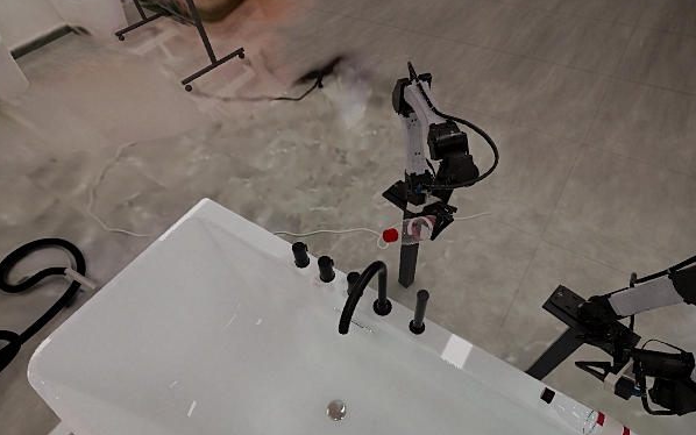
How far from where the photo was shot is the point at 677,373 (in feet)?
2.657

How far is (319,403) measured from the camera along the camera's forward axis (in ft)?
4.621

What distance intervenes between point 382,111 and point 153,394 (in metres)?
2.089

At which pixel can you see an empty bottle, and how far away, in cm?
(420, 234), 93.7 cm

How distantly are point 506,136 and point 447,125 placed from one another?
1.623 metres

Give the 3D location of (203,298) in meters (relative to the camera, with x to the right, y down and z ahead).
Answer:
(-0.567, 0.315, 1.477)

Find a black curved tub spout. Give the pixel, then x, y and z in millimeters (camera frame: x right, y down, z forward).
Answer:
[385,308], at (108, 262, 1096)

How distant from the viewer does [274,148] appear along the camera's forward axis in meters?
2.459

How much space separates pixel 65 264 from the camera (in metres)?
1.991

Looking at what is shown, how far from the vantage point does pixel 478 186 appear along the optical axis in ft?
7.020

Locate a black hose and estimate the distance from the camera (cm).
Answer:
[9, 350], 163.2 cm

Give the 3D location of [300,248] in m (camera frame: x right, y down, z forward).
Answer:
(-0.145, 0.094, 1.161)

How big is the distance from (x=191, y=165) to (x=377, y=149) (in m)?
1.182

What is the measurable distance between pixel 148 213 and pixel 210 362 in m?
1.103

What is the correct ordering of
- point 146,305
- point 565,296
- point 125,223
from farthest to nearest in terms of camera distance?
point 125,223
point 146,305
point 565,296

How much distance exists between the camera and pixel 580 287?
5.661 ft

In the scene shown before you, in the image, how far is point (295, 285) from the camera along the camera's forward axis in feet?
4.176

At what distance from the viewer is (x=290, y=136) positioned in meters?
2.521

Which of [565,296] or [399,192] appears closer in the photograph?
[565,296]
